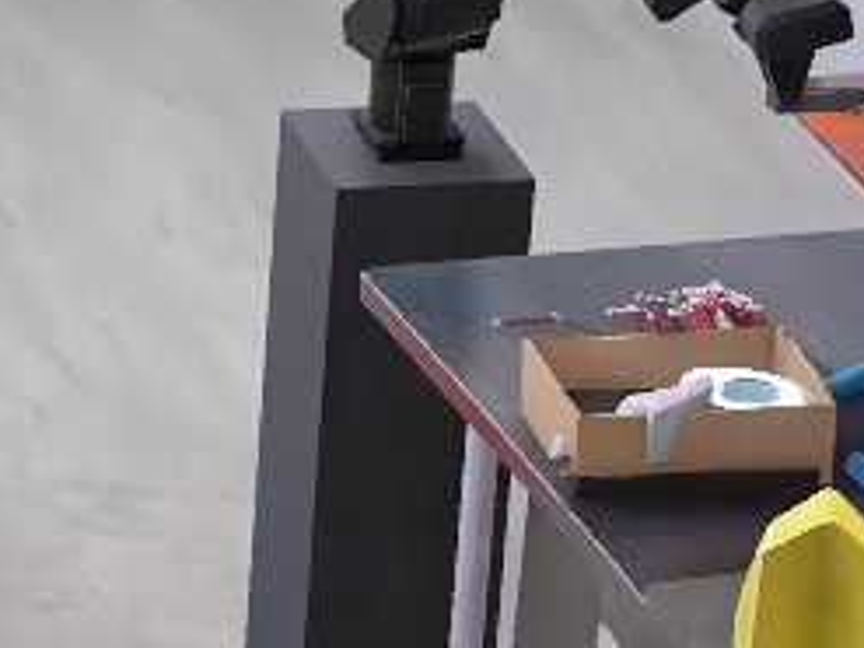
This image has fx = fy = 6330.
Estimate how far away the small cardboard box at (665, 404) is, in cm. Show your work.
Physical size ≈ 20.2 cm
Edge pixels: (521, 404), (835, 404)
Apparent size = 835 − 521 = 314 px
Distance = focal length × physical size / apparent size = 6330 × 20.2 / 314 = 407.2 cm
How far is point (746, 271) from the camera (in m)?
4.143
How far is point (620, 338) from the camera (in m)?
3.902
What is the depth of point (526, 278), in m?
4.105
